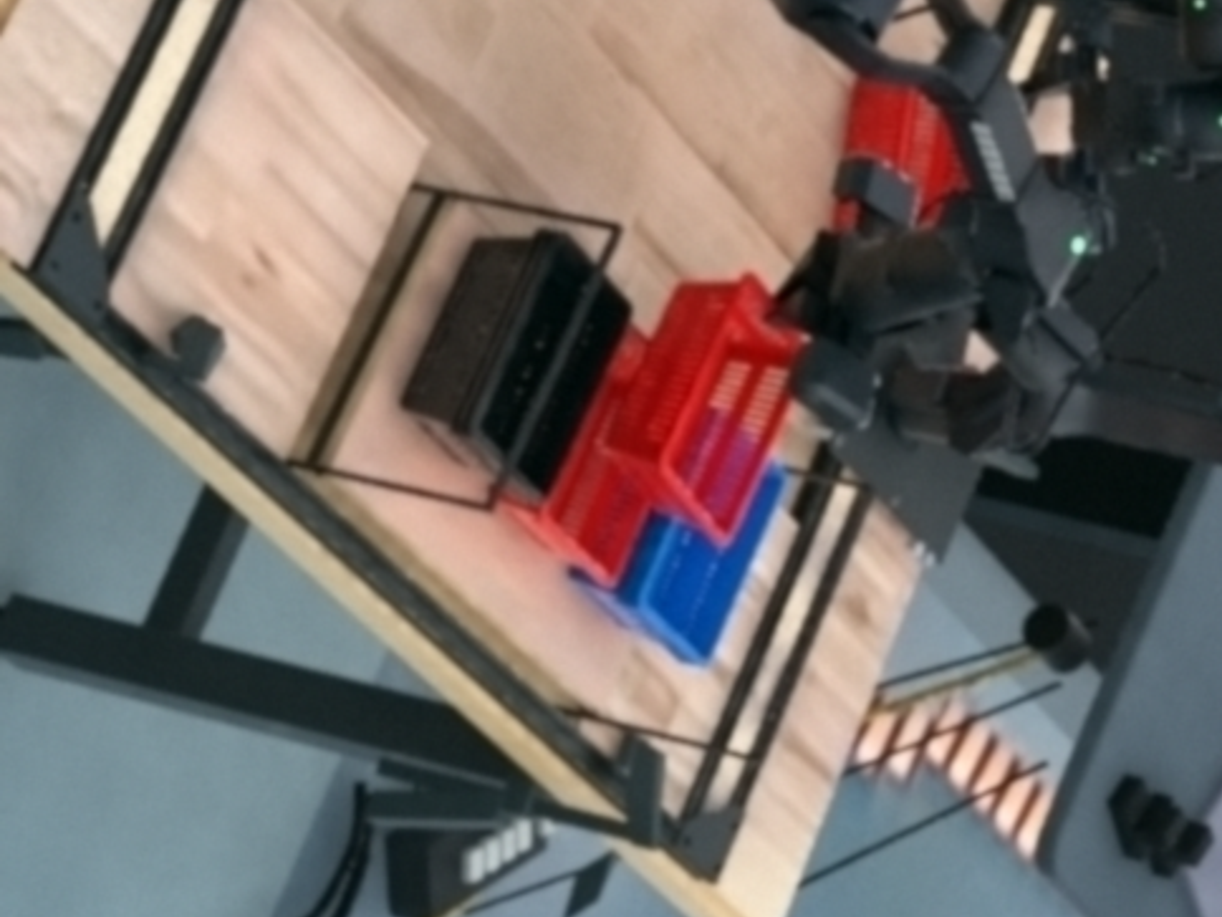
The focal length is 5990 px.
the red basket near (688, 387) actual length = 17 cm
